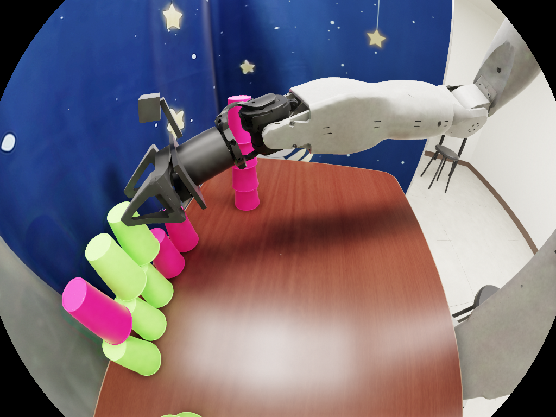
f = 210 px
[request] Tell me if the pink cup at (253, 202) is beyond 700 mm from the camera.
[reply] No
[request] Say which is more distant from the camera: the spot at (233, 328) or the spot at (133, 340).
[reply] The spot at (233, 328) is farther.
[request] Depth estimate for the spot at (422, 374), please. Report lengths in mm.
[reply] It's 189 mm away.
[request] Figure out whether the spot at (326, 93) or the spot at (384, 307) is nearer the camera.
[reply] Pretty sure it's the spot at (326, 93).
[request] Could you estimate how far the spot at (198, 171) is from the camera in mm?
[reply] Looks like 217 mm.
[request] What depth would a depth sensor at the camera report for the spot at (380, 290) in mm?
[reply] It's about 317 mm away.
